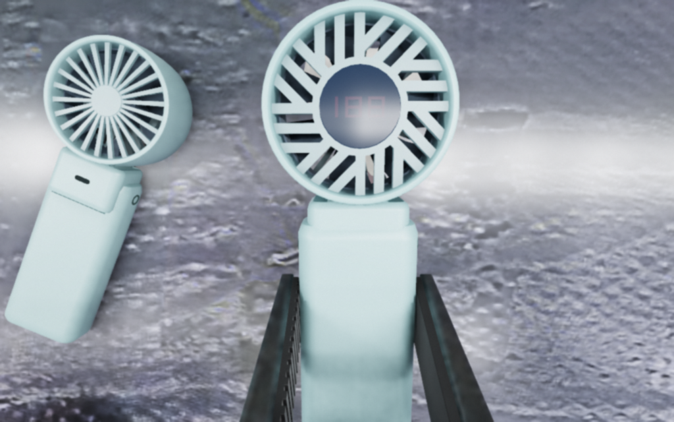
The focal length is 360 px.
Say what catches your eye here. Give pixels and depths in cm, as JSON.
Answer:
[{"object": "mint green handheld fan", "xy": [347, 333], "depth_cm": 13.4}]

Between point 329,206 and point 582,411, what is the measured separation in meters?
0.243

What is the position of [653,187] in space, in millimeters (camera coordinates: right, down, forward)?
(196, -14, 226)

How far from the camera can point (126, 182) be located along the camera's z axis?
0.205 meters

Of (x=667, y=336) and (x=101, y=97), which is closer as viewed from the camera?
(x=101, y=97)

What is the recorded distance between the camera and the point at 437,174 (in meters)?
0.225

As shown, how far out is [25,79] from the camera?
22.0 cm

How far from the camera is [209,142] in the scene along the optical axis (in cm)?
22.3

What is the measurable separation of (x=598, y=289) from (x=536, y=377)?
70 millimetres

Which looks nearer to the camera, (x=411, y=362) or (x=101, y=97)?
(x=411, y=362)

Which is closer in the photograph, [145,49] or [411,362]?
[411,362]

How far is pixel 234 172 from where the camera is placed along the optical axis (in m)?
0.225

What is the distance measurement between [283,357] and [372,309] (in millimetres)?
37

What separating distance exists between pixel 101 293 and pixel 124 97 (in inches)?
4.73

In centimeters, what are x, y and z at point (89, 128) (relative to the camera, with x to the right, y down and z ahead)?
(-13.5, -4.5, 20.0)

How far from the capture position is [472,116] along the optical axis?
0.726 ft

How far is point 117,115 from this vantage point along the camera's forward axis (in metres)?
0.191

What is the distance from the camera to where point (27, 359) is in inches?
9.41
